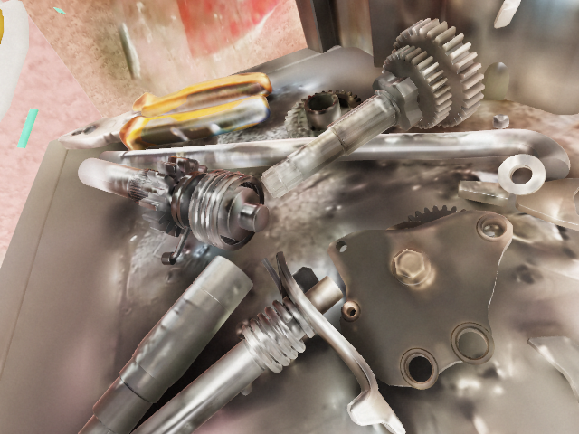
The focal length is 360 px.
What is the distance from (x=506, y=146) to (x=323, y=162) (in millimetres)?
95

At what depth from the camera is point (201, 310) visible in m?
0.16

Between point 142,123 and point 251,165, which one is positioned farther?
point 142,123

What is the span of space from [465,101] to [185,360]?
19.0 cm

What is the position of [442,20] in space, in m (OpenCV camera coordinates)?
(0.096, -0.123, 0.225)

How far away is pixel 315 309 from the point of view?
5.37 inches

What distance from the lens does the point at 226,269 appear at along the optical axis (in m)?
0.17

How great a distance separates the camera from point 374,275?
147 millimetres

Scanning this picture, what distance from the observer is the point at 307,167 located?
0.20 m

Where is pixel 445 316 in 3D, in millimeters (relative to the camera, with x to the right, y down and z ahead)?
(56, 36, 130)

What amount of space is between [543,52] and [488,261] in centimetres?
13.8

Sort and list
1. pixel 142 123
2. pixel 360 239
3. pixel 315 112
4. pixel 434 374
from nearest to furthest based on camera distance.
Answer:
pixel 434 374 < pixel 360 239 < pixel 315 112 < pixel 142 123

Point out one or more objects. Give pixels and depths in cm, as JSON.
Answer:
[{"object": "kick start shaft", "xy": [168, 196], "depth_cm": 20.2}, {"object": "orange handled pliers", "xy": [188, 117], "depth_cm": 28.1}, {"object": "steel gear shaft", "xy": [444, 70], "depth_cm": 19.2}, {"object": "dark oil pump plate", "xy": [435, 259], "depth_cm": 13.9}, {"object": "stepped metal cylinder", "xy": [186, 319], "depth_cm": 15.9}]

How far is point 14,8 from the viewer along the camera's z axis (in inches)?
5.68

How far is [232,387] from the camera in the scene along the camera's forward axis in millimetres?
138

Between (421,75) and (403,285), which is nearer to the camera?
(403,285)

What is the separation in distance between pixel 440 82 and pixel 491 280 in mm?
110

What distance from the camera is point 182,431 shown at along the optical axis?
5.34 inches
